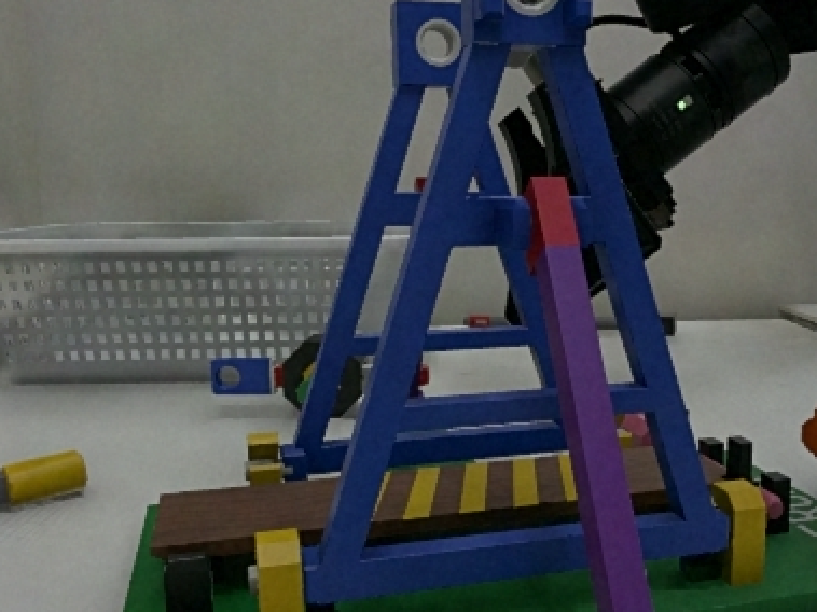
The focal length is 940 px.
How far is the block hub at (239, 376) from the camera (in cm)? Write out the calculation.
Physical size: about 4.5 cm
Edges: (211, 376), (282, 376)
Size in pixels = 282 - 211 = 71 px
Depth = focal length * physical size / size in pixels = 940 * 4.5 / 71 = 59.6 cm
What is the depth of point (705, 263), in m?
0.988
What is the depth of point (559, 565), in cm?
29.8
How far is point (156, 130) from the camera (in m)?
0.912
